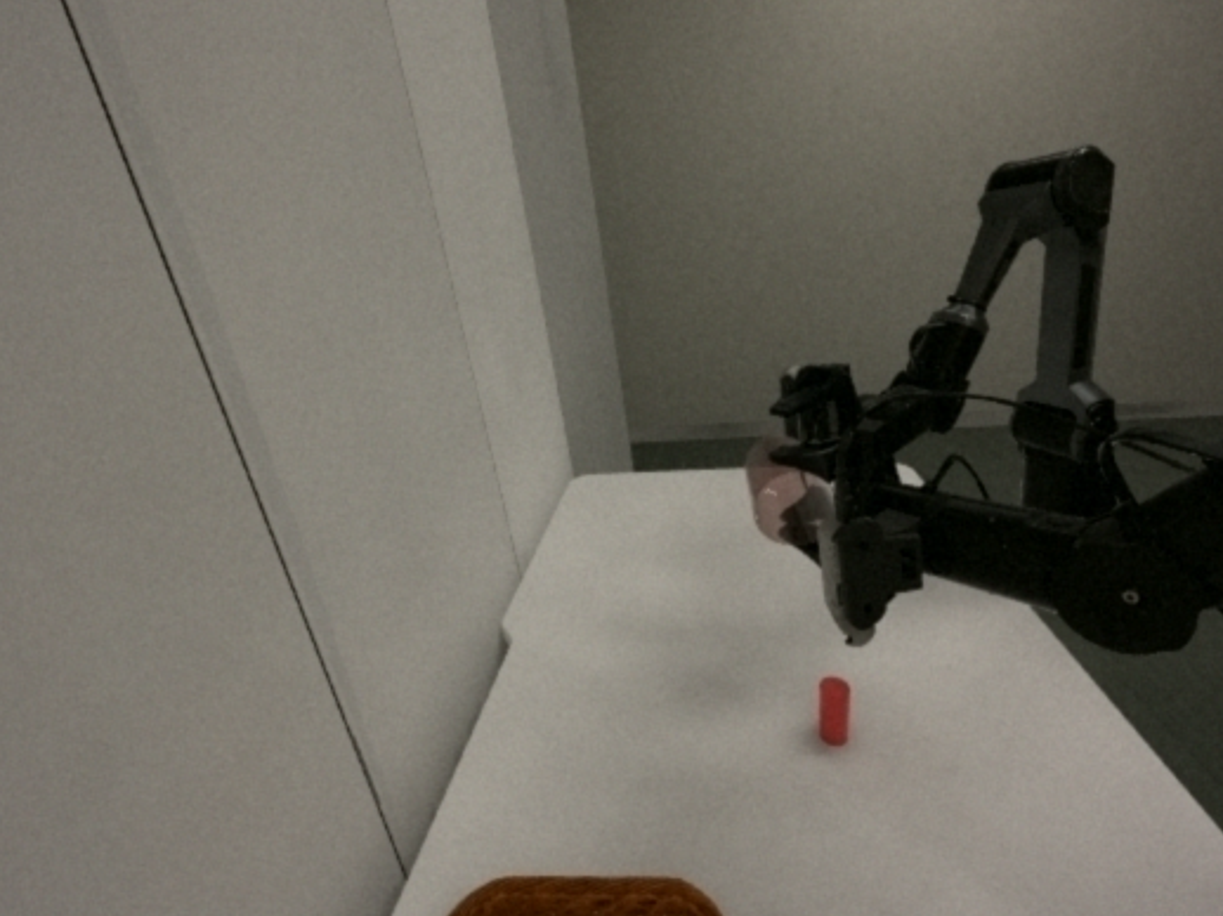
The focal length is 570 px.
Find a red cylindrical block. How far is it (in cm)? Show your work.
Position in the image: (829, 721)
Edge pixels: (834, 677), (834, 746)
Span in the image = 746 - 677 = 69 px
True span ≈ 6.4 cm
Depth = focal length * true span / span in the image = 570 * 6.4 / 69 = 52.9 cm
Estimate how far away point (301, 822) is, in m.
0.400
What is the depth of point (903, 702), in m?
0.579
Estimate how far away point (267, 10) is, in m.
0.438
